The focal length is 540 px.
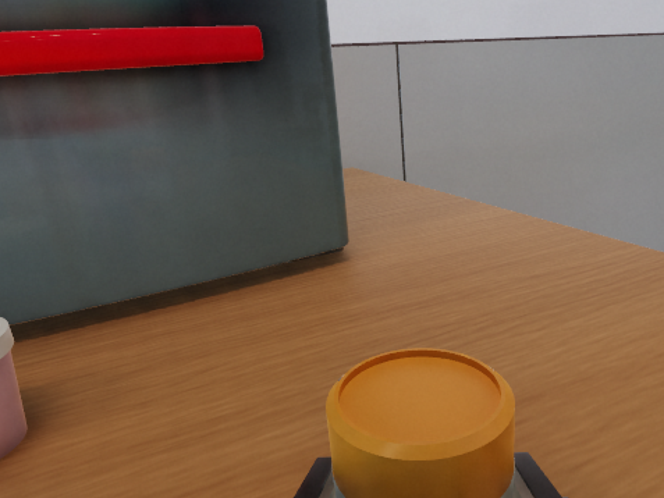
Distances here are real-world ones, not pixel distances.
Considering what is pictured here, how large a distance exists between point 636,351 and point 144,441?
0.768ft

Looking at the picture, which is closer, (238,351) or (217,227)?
(238,351)

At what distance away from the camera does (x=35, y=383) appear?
0.294 meters

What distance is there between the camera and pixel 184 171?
35.3cm

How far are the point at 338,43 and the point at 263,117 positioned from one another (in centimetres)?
54.3

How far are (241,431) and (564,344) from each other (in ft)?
0.545

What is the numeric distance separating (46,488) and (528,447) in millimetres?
185

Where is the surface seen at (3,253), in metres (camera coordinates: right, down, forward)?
(-0.188, 0.003, 0.327)

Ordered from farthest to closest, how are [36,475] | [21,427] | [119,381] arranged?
1. [119,381]
2. [21,427]
3. [36,475]

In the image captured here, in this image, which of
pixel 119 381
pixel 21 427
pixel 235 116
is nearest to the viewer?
pixel 21 427

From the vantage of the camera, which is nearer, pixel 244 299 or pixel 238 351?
pixel 238 351

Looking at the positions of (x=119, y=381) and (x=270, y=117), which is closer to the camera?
(x=119, y=381)

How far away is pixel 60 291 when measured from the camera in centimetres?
34.3

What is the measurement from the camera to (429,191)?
64.4 cm

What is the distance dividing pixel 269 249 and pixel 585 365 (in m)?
0.227

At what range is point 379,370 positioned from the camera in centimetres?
13.1

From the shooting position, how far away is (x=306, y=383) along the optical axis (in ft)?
0.858

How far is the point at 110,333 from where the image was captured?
1.133ft

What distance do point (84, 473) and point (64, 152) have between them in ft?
0.616

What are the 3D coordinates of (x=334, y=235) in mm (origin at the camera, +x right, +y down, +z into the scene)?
(3, -10, 413)

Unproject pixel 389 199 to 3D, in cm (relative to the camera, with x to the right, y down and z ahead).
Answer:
(6.8, -5.7, 62.2)

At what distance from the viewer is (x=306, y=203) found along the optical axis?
395 mm

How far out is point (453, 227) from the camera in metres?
0.489
